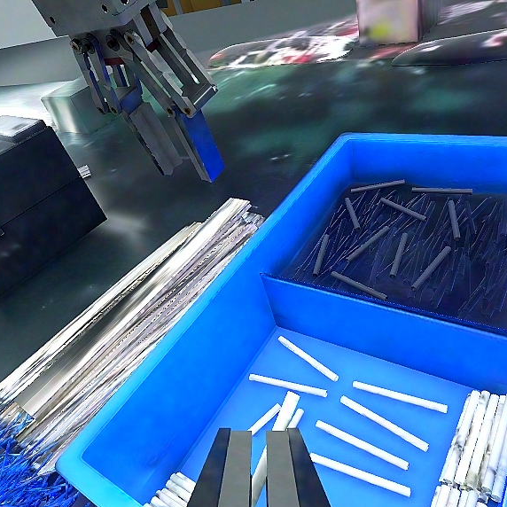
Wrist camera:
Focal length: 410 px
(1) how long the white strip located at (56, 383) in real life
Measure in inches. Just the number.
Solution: 10.3
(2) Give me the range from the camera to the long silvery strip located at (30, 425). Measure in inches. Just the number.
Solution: 11.4
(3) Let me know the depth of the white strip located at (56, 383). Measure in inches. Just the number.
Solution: 11.9
